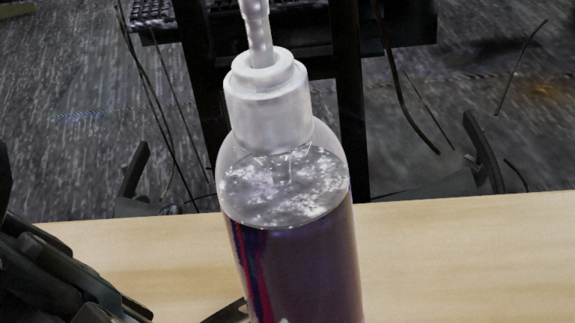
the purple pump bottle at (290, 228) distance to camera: 22 centimeters
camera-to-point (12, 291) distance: 19 centimeters
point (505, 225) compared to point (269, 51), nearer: point (269, 51)
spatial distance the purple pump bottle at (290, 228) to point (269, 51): 6 centimeters
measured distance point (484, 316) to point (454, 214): 8 centimeters
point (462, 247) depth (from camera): 39 centimeters
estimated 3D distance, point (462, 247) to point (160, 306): 17 centimeters
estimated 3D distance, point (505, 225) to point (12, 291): 29 centimeters
